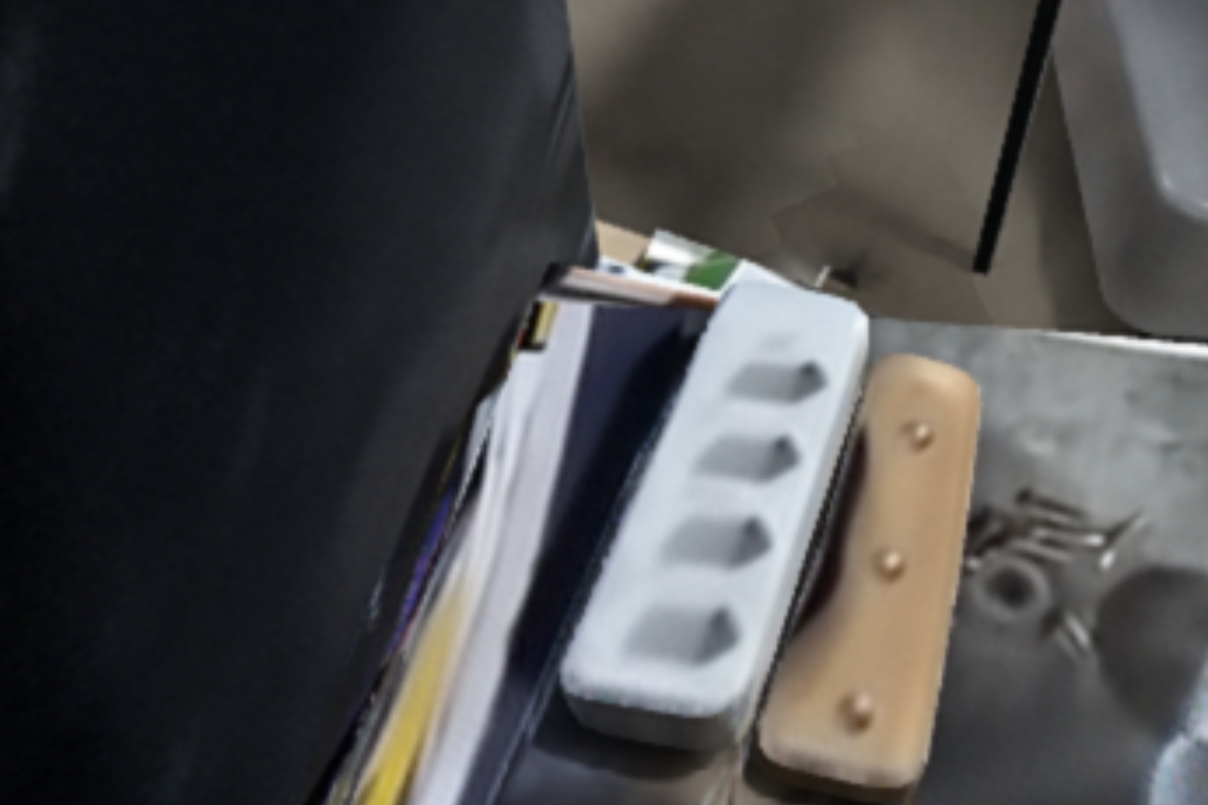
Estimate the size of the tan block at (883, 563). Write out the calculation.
Physical size ~ 13.4 cm
Edge pixels: (830, 794), (930, 361)
Apparent size = sqrt((930 - 830)**2 + (794 - 361)**2) = 444 px
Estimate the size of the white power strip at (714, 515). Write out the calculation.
Physical size ~ 14.2 cm
Edge pixels: (641, 741), (789, 287)
Apparent size = sqrt((789 - 641)**2 + (741 - 287)**2) = 478 px
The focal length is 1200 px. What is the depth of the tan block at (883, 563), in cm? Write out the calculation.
Distance = focal length * physical size / apparent size = 1200 * 13.4 / 444 = 36.2 cm
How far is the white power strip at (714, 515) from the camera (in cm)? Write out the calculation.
Distance = focal length * physical size / apparent size = 1200 * 14.2 / 478 = 35.6 cm
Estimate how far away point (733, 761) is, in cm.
32.1
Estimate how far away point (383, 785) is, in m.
0.321
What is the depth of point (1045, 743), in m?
0.320
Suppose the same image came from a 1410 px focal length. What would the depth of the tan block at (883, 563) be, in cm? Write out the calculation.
Distance = focal length * physical size / apparent size = 1410 * 13.4 / 444 = 42.6 cm
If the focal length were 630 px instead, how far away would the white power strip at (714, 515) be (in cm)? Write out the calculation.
Distance = focal length * physical size / apparent size = 630 * 14.2 / 478 = 18.7 cm
